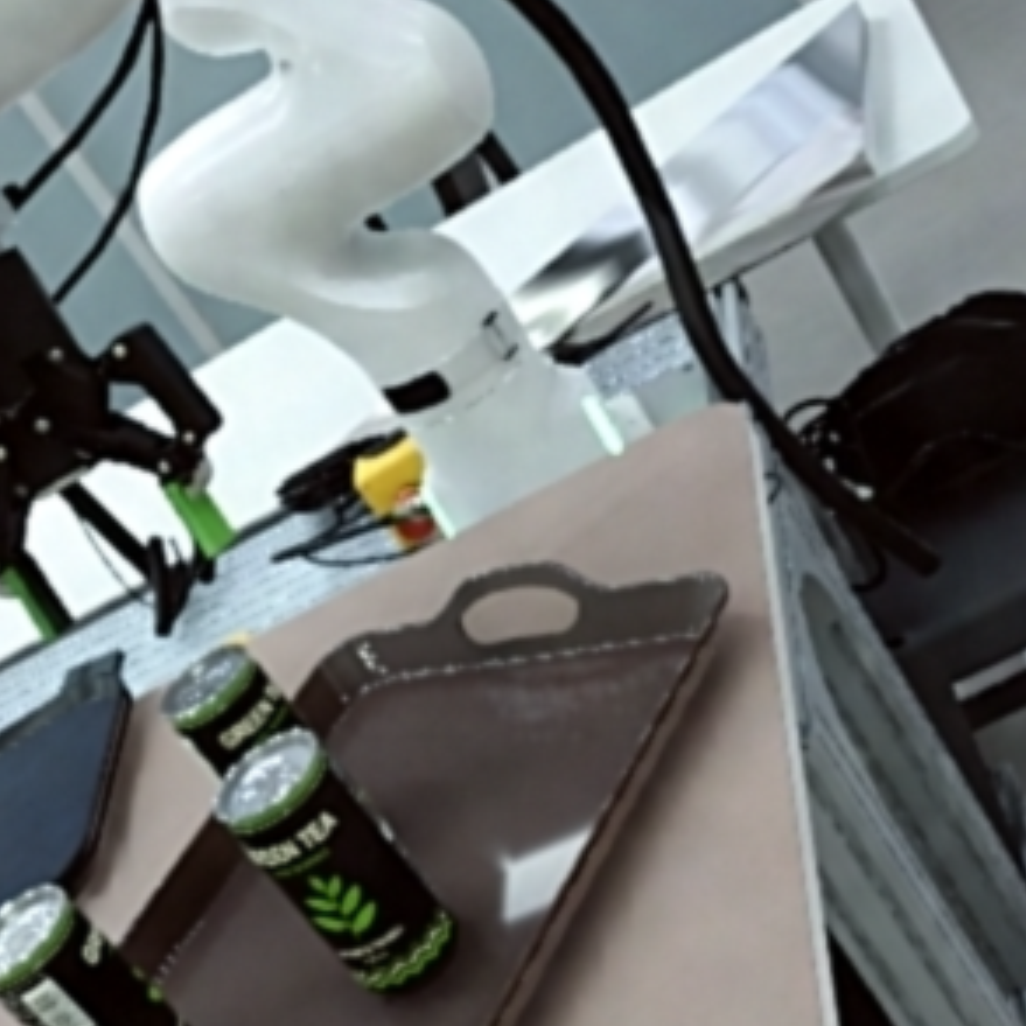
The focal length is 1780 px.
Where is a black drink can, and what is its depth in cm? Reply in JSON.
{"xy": [299, 831], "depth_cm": 72.7}
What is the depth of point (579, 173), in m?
2.07
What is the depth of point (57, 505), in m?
2.30
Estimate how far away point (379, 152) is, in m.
1.13
